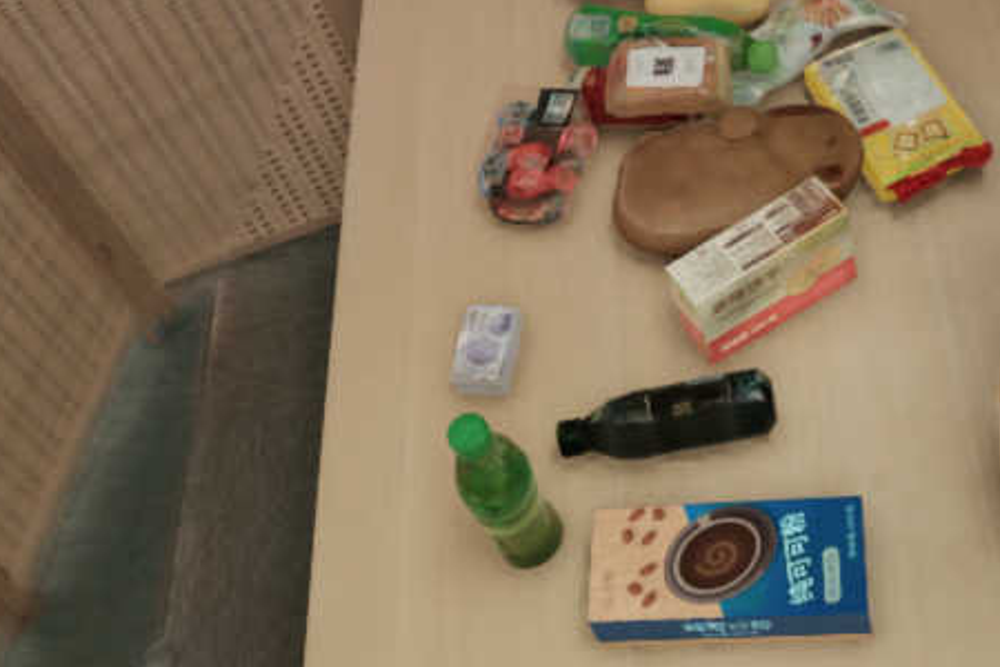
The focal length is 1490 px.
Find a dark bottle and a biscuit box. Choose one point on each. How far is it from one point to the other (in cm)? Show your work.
Dark bottle: at (652, 436), depth ~ 119.0 cm
Biscuit box: at (785, 245), depth ~ 121.0 cm
Gap across the image ~ 18.8 cm
Depth gap = 121.0 - 119.0 = 2.0 cm
Total distance = sqrt(gap across the image**2 + depth gap**2) = sqrt(18.8**2 + 2.0**2) = 18.9 cm
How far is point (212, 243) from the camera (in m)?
2.358
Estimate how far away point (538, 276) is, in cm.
137.0
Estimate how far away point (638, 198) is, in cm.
131.1
